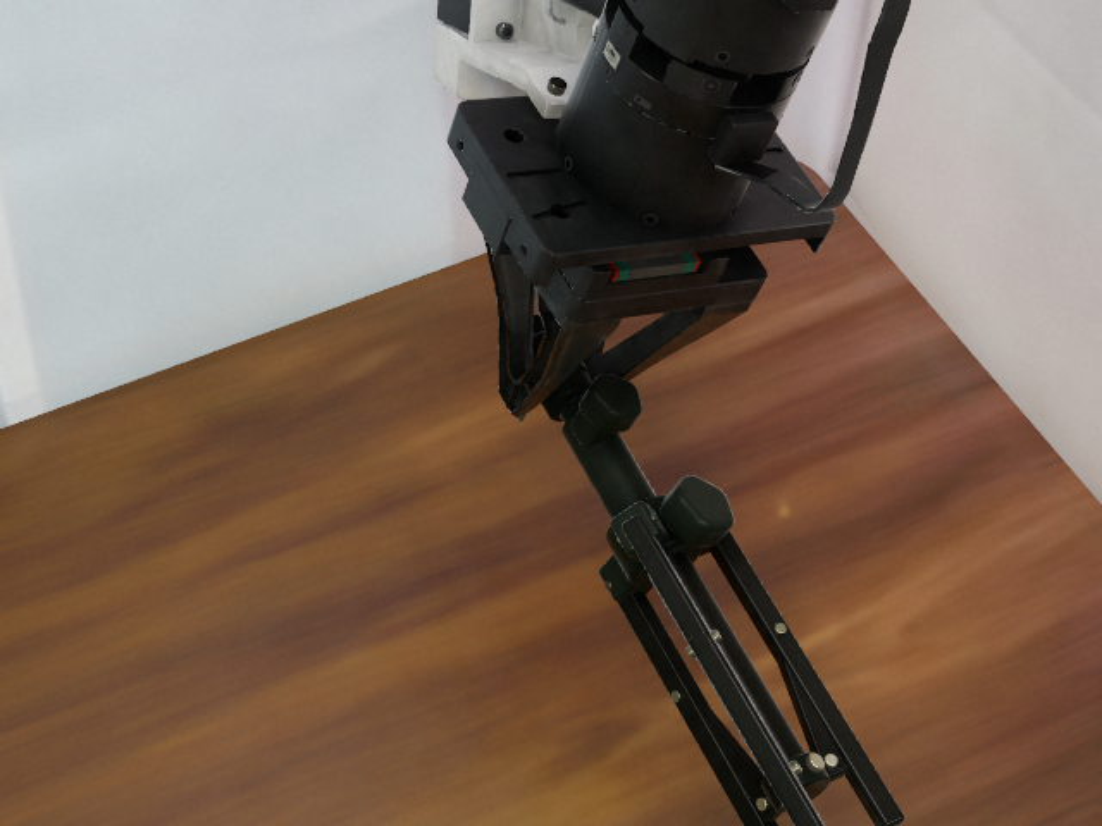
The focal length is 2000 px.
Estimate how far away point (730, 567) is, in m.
0.60
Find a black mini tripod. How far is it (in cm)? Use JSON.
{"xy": [787, 783], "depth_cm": 54.2}
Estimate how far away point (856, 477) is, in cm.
73.8
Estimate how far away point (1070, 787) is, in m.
0.66
